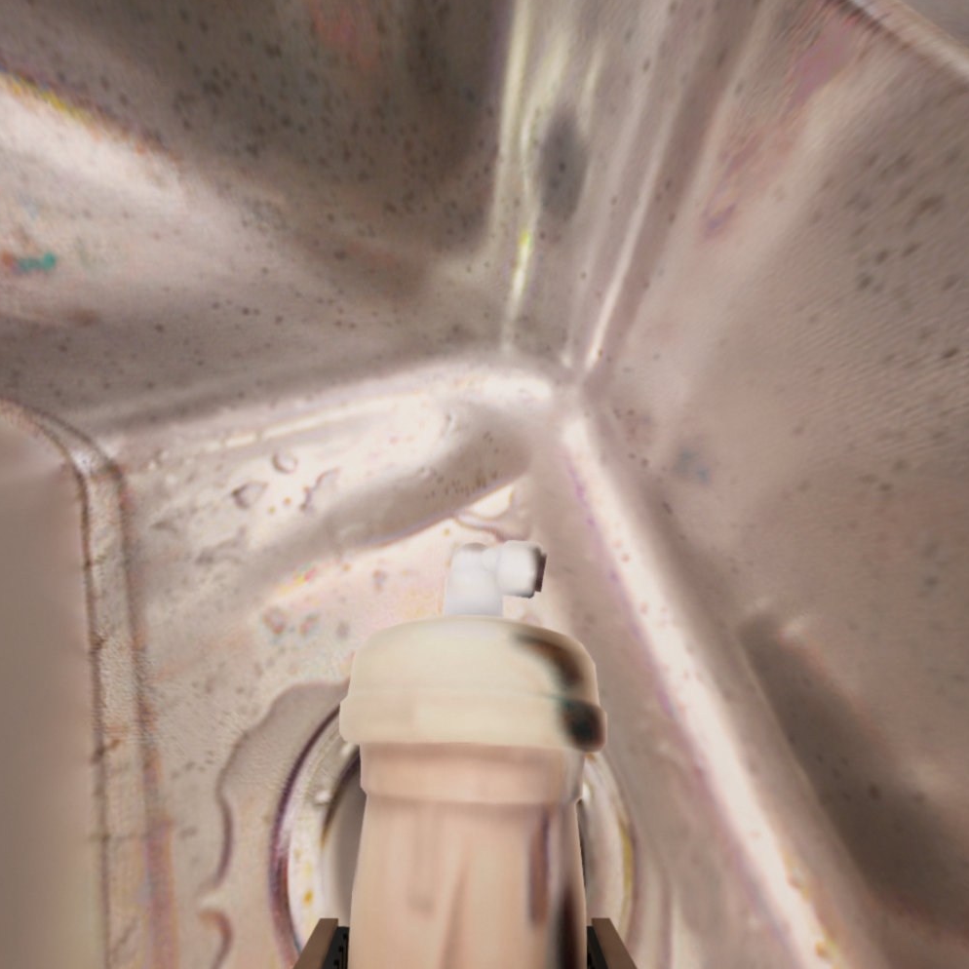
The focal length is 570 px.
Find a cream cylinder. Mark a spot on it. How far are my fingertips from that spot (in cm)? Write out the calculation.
Where the fingertips would meet: at (464, 961), depth ≈ 12.8 cm
Cream cylinder: at (509, 720), depth ≈ 10.8 cm
Forward = object depth - fingertip depth = 10.8 - 12.8 = -2.0 cm
Right of the fingertips ≈ 0.9 cm
Down from the fingertips ≈ -6.2 cm
Distance = sqrt(forward^2 + right^2 + down^2) = sqrt((-2.0)^2 + 0.9^2 + (-6.2)^2) = 6.6 cm
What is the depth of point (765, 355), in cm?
13.4
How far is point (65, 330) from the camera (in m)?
0.195
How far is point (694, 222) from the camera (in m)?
0.146
